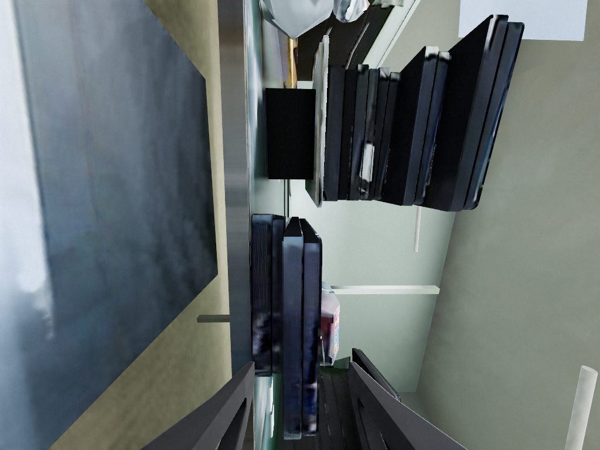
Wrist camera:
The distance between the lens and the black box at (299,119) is 23.7 centimeters.
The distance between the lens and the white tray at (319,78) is 20.0 centimeters.
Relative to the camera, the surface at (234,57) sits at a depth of 13.9 centimeters.
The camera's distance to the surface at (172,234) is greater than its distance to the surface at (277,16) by 6.8 centimeters.
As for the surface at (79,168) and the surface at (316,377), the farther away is the surface at (79,168).
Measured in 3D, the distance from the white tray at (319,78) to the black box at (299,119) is 5.0 centimeters.
